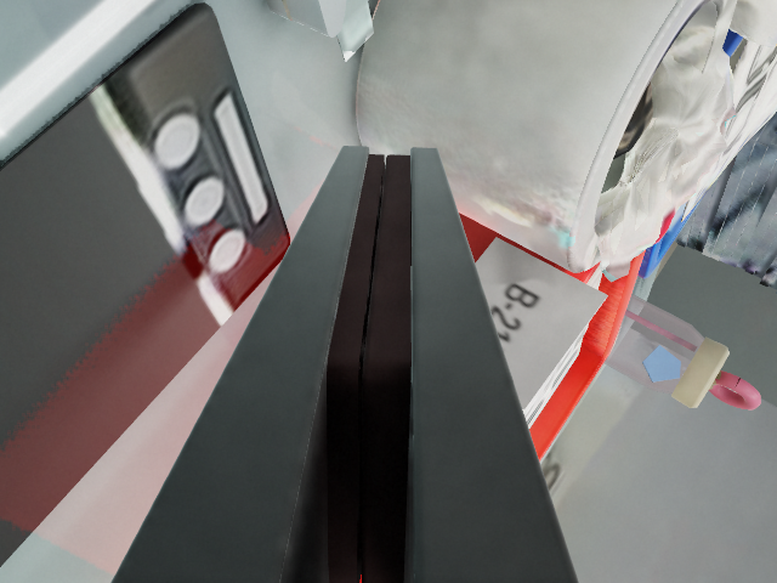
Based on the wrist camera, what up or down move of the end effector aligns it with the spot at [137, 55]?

1.2 cm up

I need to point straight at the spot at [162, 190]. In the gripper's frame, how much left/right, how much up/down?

6.0 cm left, then 2.2 cm down

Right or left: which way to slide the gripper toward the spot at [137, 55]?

left

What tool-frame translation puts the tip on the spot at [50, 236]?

7.7 cm left, then 2.5 cm down, then 6.3 cm forward

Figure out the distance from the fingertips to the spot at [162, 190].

11.0 cm

